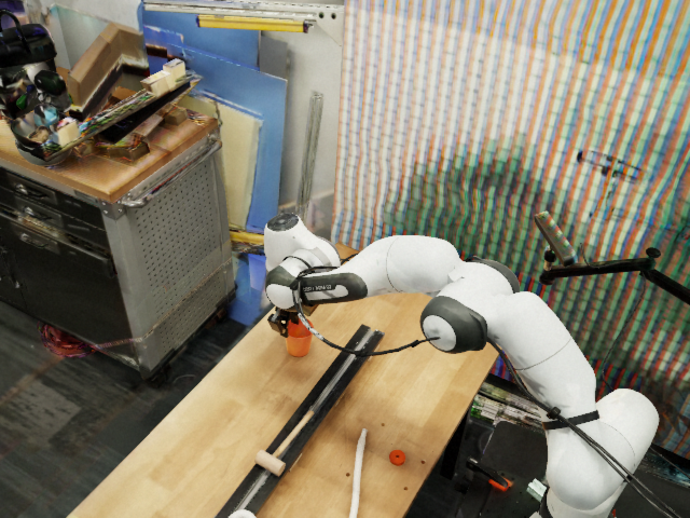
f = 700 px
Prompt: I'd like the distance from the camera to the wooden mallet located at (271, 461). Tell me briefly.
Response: 1.48m.

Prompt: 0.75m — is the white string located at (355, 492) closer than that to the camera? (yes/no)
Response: no

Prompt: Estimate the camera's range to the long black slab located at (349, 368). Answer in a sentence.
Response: I'd say 1.72m.

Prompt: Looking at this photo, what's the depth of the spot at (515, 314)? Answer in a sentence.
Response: I'd estimate 1.15m.

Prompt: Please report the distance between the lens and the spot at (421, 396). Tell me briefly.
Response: Roughly 1.73m.

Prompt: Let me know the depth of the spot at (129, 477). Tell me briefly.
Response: Depth: 1.54m.

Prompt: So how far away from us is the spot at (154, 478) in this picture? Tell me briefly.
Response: Roughly 1.54m.

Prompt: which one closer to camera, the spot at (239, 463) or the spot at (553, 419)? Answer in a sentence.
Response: The nearer one is the spot at (553, 419).

